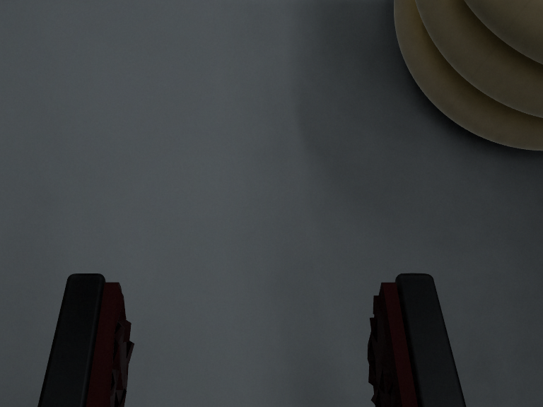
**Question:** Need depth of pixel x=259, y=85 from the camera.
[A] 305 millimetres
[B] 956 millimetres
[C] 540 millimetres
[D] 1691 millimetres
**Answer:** A

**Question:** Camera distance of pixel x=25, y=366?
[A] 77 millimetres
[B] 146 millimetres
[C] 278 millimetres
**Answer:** C

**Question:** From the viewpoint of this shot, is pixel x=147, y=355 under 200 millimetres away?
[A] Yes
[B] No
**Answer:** B

